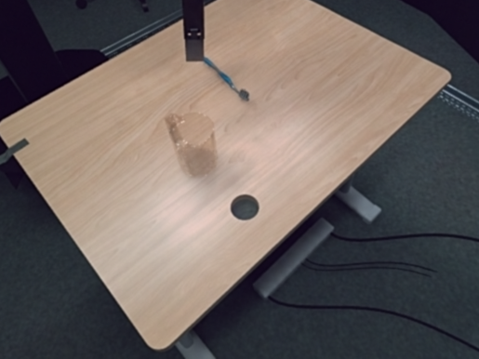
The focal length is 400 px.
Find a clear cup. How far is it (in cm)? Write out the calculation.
Position in the image: (192, 132)
Edges: (186, 113), (206, 175)
Span in pixels = √((206 − 186)² + (175 − 113)²) = 65 px
Actual span ≈ 12.0 cm
Depth = focal length × actual span ÷ span in pixels = 400 × 12.0 ÷ 65 = 73.8 cm
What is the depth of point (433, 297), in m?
1.194
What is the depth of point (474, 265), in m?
1.243
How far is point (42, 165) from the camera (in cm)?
78.1
